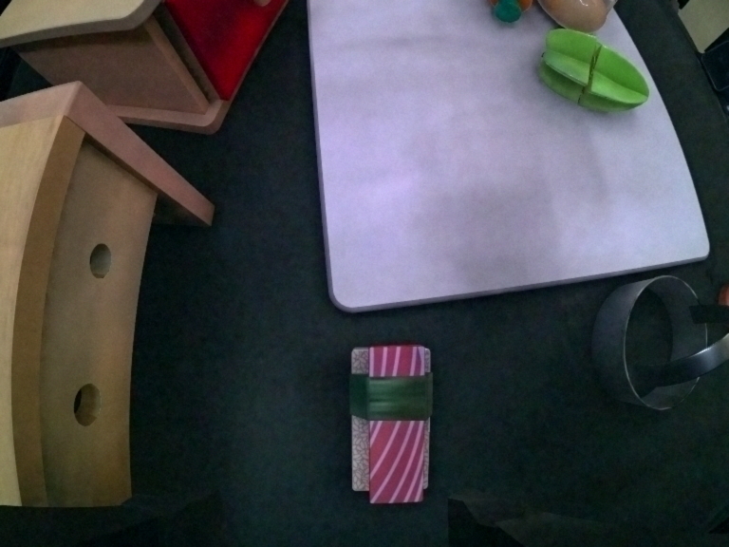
What's the distance to the metal biscuit cutter @ (x=687, y=328) from the camera position? I need it in millimetres.
177 mm.
What's the distance to the green toy star fruit @ (x=570, y=66) from the camera position? I need it in millimetres.
179 mm.
Depth reading at the spot at pixel (x=39, y=481)? I need it in millimetres.
69 mm.
Taking depth into account, what's the distance between the green toy star fruit @ (x=570, y=66) and the metal biscuit cutter @ (x=687, y=328)? I need it in millimetres.
183 mm.
Could you tell me how far apart the spot at pixel (x=520, y=486) and the spot at pixel (x=218, y=477) really are? I need it in millimetres.
175 mm.
Of the two, the spot at pixel (x=497, y=17) and the spot at pixel (x=520, y=486), which one is farther back?
The spot at pixel (x=497, y=17).
Between the spot at pixel (x=497, y=17) and the spot at pixel (x=239, y=313), what's the distance? I need it in millimetres.
261 mm.
Distance of the spot at pixel (x=142, y=381) relative to the spot at pixel (x=312, y=461)? I need it in millimetres.
110 mm.
